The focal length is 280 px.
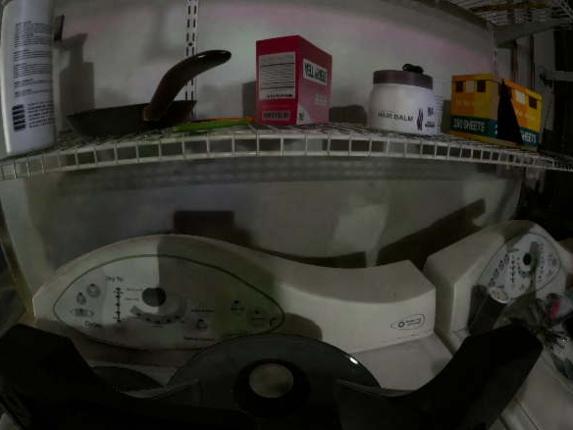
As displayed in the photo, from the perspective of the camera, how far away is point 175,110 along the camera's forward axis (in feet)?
1.03

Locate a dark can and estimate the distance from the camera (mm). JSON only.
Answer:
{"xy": [483, 324], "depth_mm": 365}

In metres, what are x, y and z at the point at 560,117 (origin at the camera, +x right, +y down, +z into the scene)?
(1.224, -0.425, 0.770)

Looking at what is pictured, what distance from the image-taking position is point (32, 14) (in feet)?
0.57

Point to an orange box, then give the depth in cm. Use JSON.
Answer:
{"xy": [493, 111], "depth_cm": 38.7}

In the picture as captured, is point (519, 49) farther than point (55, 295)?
Yes

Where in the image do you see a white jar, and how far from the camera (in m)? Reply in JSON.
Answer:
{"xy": [409, 111], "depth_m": 0.326}

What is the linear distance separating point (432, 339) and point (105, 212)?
2.401 feet

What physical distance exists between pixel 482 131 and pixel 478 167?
419 mm

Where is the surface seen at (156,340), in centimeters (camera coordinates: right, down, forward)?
(-18.0, 17.6, 33.8)

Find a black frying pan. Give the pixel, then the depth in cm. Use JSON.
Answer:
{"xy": [177, 115], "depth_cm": 32.3}

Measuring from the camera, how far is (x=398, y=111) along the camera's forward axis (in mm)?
331

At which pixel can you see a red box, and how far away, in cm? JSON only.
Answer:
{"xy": [307, 70], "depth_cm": 35.7}

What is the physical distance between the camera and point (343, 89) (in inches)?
23.31

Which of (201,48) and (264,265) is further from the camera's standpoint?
(201,48)

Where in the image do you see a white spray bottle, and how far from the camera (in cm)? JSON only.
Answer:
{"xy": [26, 90], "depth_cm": 20.9}

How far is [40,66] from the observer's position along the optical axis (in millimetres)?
215

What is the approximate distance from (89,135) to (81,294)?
22.6cm

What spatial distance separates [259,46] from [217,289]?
0.34m

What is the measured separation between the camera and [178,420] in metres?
0.03

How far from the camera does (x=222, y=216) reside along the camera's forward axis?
643mm

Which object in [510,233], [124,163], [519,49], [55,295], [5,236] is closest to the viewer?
[124,163]

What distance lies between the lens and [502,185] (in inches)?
31.40
